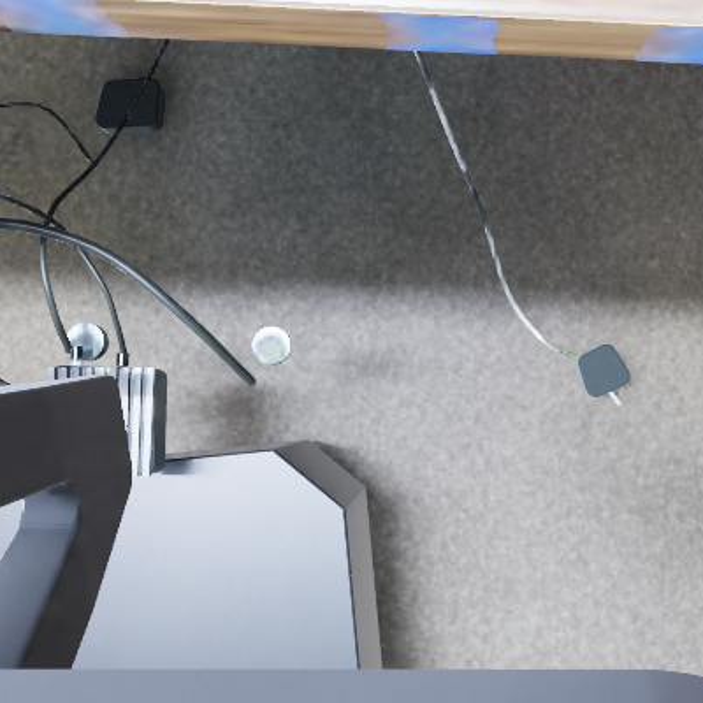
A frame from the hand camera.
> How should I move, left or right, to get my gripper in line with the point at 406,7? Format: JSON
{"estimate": "left"}
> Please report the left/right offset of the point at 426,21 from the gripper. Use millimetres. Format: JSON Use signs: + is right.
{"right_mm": -17}
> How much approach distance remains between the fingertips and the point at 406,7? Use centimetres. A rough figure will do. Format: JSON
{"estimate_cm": 14}
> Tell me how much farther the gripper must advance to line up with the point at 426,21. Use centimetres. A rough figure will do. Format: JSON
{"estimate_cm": 14}
